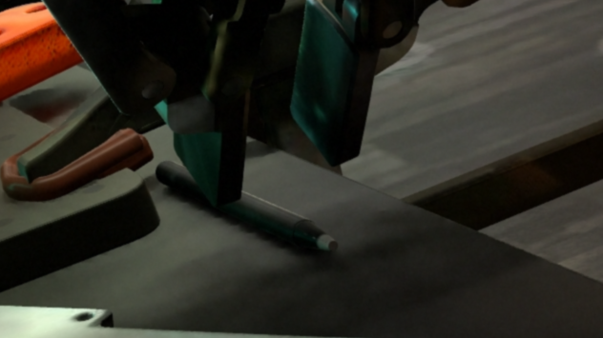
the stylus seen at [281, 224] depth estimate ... 43 cm
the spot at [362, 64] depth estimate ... 41 cm
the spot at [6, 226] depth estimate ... 46 cm
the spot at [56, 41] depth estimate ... 59 cm
